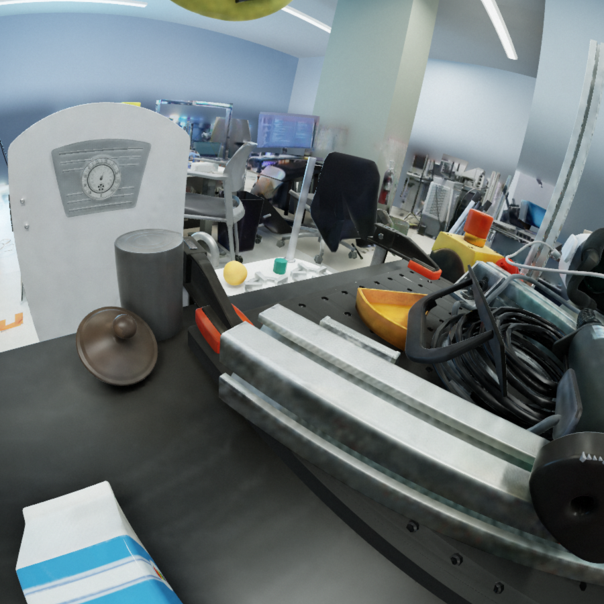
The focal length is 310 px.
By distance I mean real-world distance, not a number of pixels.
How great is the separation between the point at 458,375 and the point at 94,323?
21.4 centimetres

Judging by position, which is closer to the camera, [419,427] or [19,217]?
[419,427]

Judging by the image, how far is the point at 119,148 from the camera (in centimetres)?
31.2

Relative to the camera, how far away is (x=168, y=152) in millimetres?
364

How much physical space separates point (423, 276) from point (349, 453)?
0.905 feet

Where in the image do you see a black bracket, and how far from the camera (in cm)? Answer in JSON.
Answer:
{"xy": [419, 341], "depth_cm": 17.2}

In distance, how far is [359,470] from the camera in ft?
0.345

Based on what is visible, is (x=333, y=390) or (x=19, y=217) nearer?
(x=333, y=390)

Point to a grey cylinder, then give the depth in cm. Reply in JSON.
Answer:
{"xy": [150, 280], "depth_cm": 16.1}

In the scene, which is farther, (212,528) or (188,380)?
(188,380)

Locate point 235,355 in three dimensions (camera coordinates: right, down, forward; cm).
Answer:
(-2.7, 2.1, 12.2)

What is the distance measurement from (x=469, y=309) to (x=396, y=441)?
0.710ft

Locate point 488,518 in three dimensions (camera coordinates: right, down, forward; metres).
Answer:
(0.075, 0.089, 0.089)

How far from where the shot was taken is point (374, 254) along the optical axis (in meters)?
0.404

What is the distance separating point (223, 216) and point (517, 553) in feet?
4.940

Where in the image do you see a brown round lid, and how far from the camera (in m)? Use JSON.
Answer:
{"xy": [112, 337], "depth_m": 0.143}

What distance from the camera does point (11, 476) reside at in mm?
80

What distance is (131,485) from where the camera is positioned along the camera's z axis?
0.103 metres

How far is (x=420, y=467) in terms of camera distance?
0.290 ft

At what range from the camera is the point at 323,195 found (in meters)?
1.948
